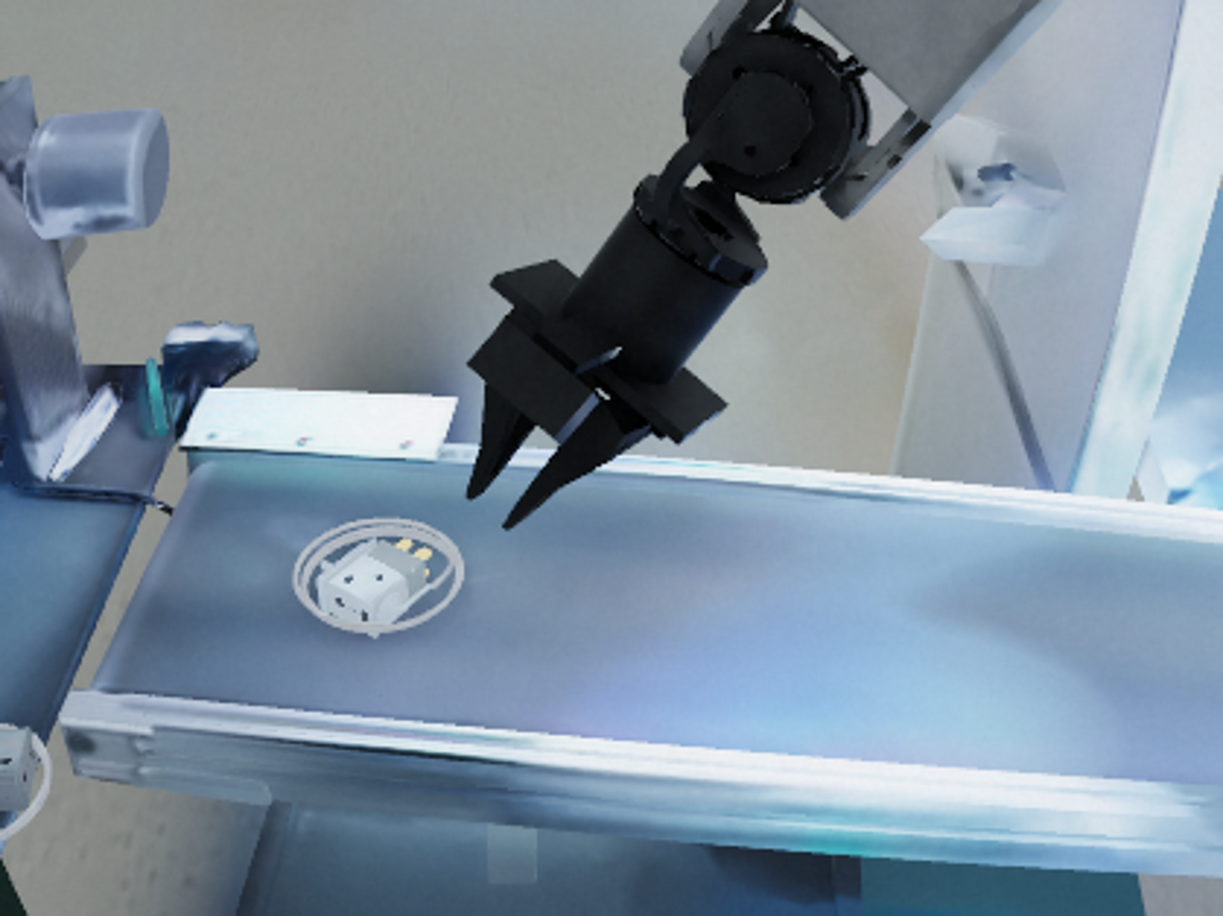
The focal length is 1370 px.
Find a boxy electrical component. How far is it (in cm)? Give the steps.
Location: (380, 596)
Edge pixels: (300, 598), (458, 551)
Span in pixels = √((458 - 300)² + (598 - 551)²) = 165 px
Real span ≈ 8.5 cm
Distance from the camera = focal length × real span / span in pixels = 1370 × 8.5 / 165 = 70.6 cm
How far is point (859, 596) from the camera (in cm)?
68.5
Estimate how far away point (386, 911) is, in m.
0.86
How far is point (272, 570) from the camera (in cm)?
72.0
